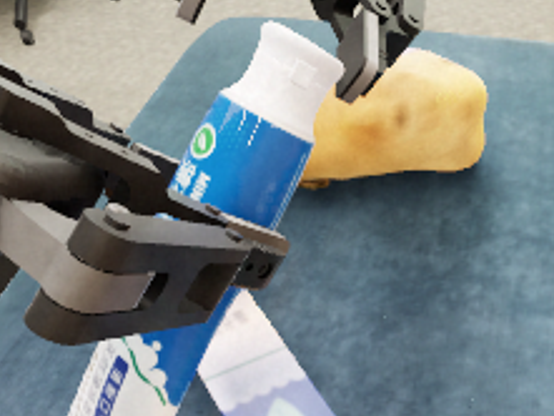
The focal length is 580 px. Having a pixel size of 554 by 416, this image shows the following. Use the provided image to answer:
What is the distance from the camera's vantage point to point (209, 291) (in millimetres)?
157

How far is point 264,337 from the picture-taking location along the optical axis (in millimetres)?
390

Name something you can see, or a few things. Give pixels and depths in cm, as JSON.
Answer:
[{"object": "toothpaste tube", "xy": [244, 126], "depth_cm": 19.8}]

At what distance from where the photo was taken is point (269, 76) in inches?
7.89

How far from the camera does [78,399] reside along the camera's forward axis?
0.244m

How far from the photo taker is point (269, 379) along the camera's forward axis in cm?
36.8

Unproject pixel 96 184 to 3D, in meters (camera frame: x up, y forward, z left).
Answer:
(0.005, 0.154, 0.042)

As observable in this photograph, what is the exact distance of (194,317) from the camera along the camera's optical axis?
0.506 ft

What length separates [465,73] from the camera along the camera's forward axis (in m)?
0.456

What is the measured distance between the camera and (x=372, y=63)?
0.731 ft
